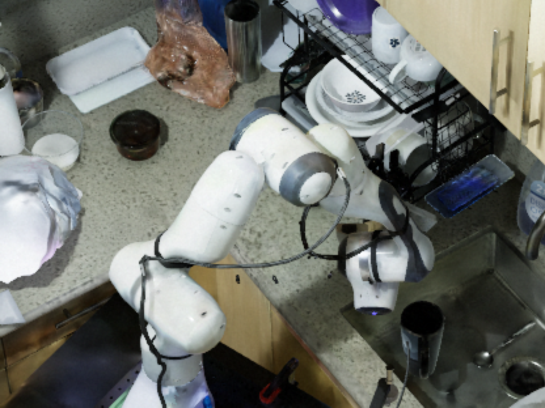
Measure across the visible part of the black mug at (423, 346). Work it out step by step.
Physical span ≈ 15.3 cm
Edge pixels: (423, 300), (423, 378)
Apparent span = 378 - 300 = 78 px
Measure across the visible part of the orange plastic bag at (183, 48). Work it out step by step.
Physical span ≈ 15.7 cm
Edge pixels: (146, 68), (210, 35)
Apparent span = sqrt((210 - 146)^2 + (68 - 35)^2) = 72 px
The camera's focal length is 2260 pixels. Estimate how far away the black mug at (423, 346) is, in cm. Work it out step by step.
Distance from the camera = focal length * physical span / apparent span = 2260 * 15.3 / 78 = 443.3 cm
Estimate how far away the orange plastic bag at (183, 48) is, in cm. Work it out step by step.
Distance from the camera = focal length * physical span / apparent span = 2260 * 15.7 / 72 = 492.8 cm
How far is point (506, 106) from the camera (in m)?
3.956
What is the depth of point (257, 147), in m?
3.957
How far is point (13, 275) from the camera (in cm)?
440.0
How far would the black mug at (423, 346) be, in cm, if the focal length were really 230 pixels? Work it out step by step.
Distance from the camera = focal length * physical span / apparent span = 230 * 15.3 / 78 = 45.1 cm
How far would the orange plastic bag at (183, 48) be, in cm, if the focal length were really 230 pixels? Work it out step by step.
Distance from the camera = focal length * physical span / apparent span = 230 * 15.7 / 72 = 50.2 cm
